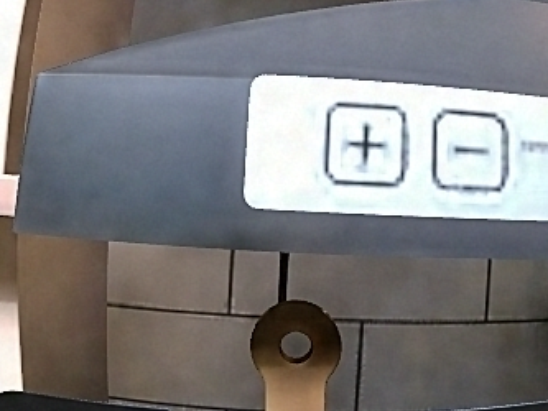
The scene depth at the spot at (525, 406) is 4.4 centimetres.
The image puts the spot at (10, 170) at a depth of 12.1 centimetres.
From the viewpoint of this photo, the spot at (445, 178) is 8.9 centimetres away.
